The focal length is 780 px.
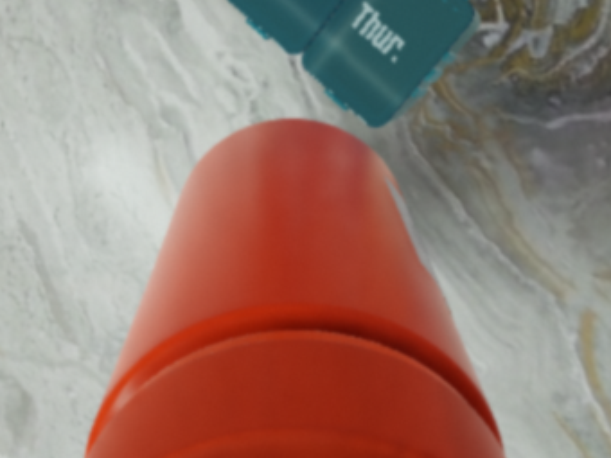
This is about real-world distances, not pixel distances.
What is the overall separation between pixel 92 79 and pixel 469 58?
12.1cm

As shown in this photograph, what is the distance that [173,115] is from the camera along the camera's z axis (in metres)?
0.240

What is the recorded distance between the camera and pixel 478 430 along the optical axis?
0.083 meters

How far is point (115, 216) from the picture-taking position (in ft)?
0.827

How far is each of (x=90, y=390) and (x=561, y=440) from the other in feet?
0.491

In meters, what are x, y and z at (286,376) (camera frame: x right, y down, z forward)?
(-0.002, 0.014, 0.077)

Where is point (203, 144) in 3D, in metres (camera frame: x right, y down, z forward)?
(-0.031, -0.026, 0.237)

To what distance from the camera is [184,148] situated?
0.787ft

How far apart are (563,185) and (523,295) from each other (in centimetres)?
3.1

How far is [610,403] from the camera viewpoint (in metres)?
0.208

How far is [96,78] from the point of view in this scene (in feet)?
0.812

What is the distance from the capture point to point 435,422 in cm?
7.6

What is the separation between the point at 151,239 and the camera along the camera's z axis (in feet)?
0.816

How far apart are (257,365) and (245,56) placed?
164 mm

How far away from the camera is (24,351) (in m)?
0.273

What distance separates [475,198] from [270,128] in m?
0.075

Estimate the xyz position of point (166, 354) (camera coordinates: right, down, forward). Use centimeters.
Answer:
(-1.6, 1.4, 8.9)
